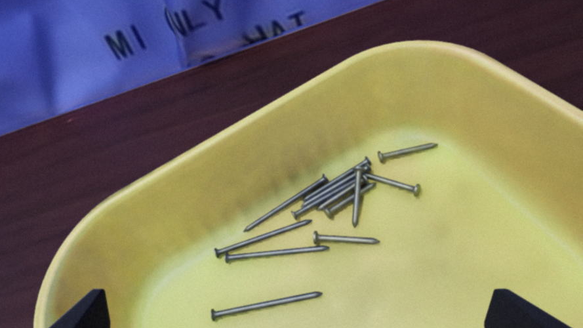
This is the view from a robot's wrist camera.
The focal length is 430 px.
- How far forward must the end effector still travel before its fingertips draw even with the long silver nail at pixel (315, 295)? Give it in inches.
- Roughly 3.2in ahead of the tips.
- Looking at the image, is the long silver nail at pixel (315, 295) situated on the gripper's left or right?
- For the long silver nail at pixel (315, 295), it's right.
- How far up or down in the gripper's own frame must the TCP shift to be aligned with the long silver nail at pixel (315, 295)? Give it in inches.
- The up/down offset of the long silver nail at pixel (315, 295) from the tool axis, in the gripper frame, is 3.4in down.
